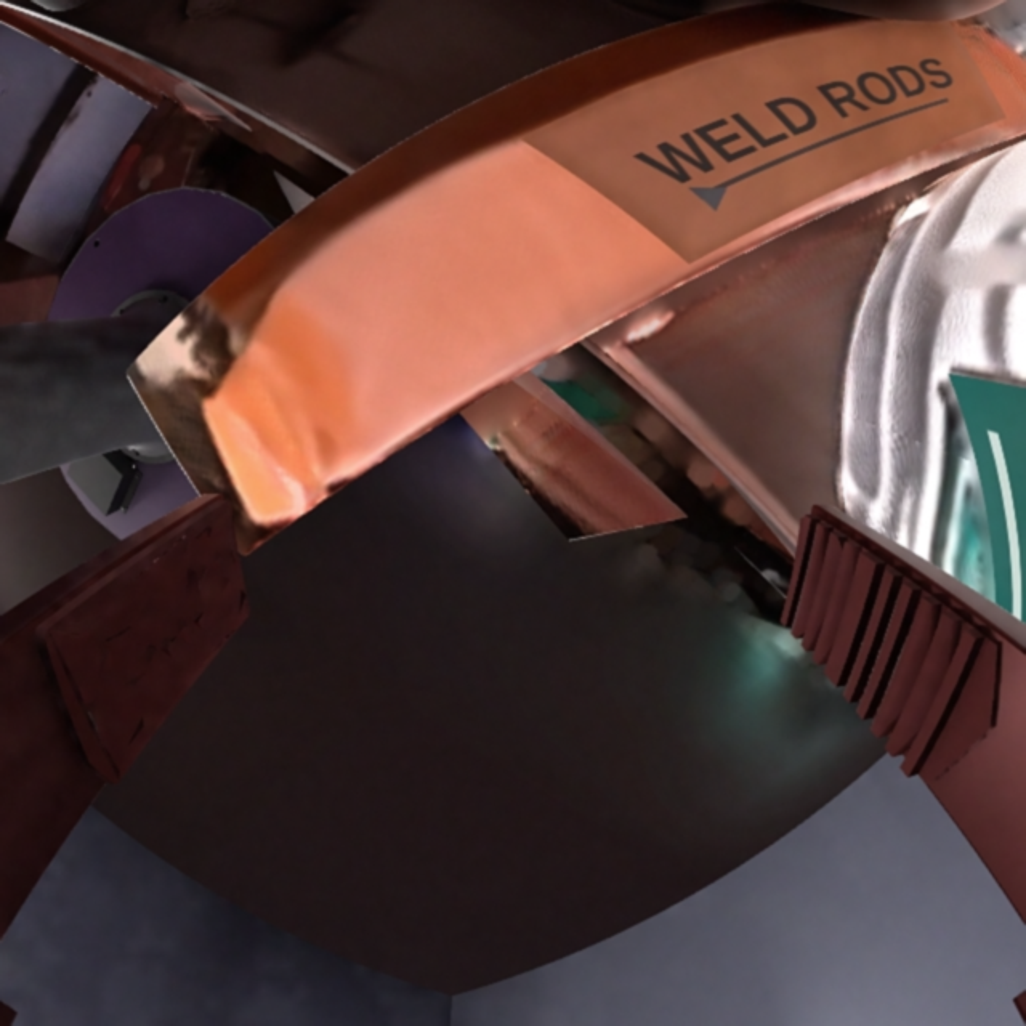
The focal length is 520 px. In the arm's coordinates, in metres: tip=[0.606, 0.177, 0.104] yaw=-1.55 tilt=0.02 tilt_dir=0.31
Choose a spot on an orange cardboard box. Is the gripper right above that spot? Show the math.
Orange cardboard box: at (763, 127)
Where the gripper would land: (514, 439)
Error right in the image ~ 0.062 m
Error up in the image ~ 0.101 m
Image right, in the arm's axes = (cos(yaw), sin(yaw)) = (cos(-1.55), sin(-1.55)) = (0.021, -1.000)
Image up, in the arm's axes = (-sin(yaw), cos(yaw)) = (1.000, 0.021)
Move = error right * image right + error up * image up = 0.062 * (0.021, -1.000) + 0.101 * (1.000, 0.021) = (0.102, -0.060) m
Goal = tip + move = (0.606, 0.177) + (0.102, -0.060) = (0.708, 0.117) m
Distance to move = sqrt(0.102**2 + (-0.060)**2) = 0.118 m
Lined up (within 0.02 m)? 0.118 >= 0.02, so no
